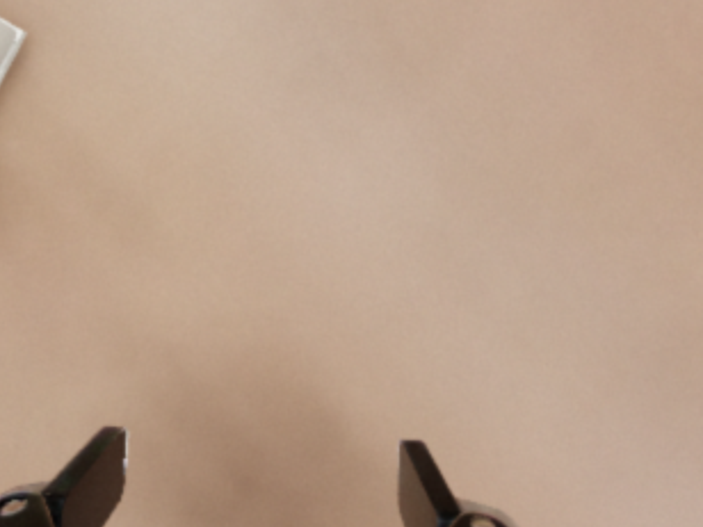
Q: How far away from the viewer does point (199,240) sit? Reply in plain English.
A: Approximately 28.8 cm.
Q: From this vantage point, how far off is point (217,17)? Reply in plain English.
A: Maybe 27.3 cm.
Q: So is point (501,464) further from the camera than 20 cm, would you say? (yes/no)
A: yes
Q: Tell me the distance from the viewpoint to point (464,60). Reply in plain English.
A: I'd say 30.3 cm.
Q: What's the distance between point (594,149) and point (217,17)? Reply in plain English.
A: That's roughly 27.4 cm.
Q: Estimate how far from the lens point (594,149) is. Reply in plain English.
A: Approximately 32.4 cm.
